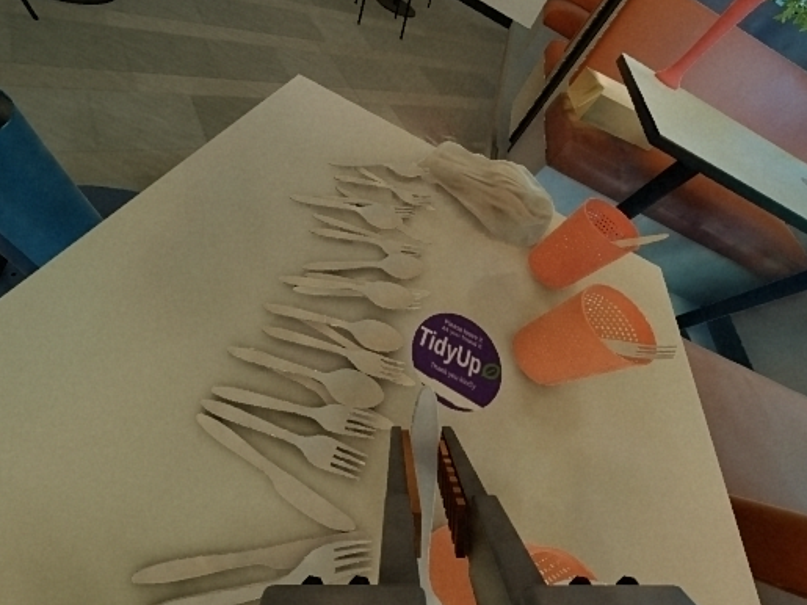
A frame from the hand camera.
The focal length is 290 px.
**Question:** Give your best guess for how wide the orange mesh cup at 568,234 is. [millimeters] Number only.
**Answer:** 81

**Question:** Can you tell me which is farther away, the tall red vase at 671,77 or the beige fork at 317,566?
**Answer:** tall red vase

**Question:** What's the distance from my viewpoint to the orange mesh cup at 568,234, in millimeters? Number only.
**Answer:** 397

